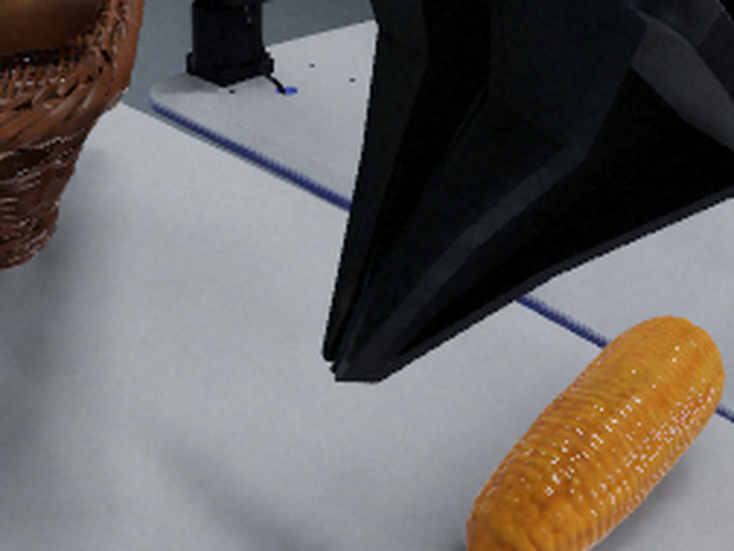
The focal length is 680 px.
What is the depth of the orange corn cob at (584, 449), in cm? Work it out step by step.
True span ≈ 4.3 cm
Edges: (544, 411), (640, 503)
Span in pixels = √((640 - 544)² + (503 - 411)²) = 133 px
Distance = focal length · true span / span in pixels = 680 · 4.3 / 133 = 22.0 cm
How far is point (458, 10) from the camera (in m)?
0.093
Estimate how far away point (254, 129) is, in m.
0.458
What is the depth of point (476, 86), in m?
0.105
